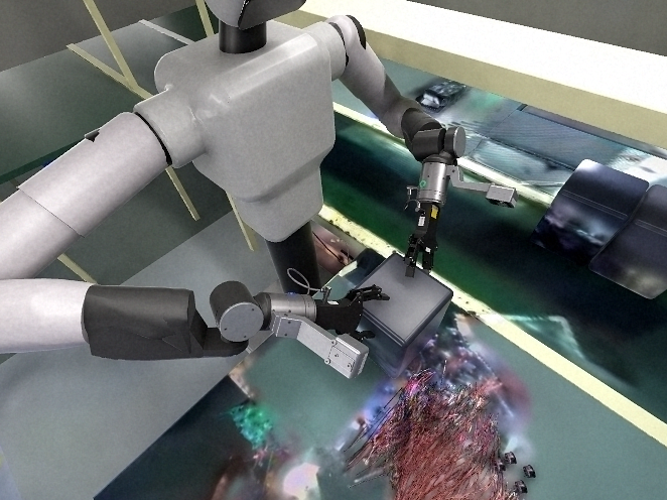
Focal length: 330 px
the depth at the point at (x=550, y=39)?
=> approximately 64.3 cm
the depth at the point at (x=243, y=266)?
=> approximately 185.0 cm
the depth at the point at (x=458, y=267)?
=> approximately 88.3 cm
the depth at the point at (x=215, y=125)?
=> approximately 48.6 cm
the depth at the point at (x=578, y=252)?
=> approximately 83.3 cm
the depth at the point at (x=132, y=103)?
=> approximately 157.6 cm
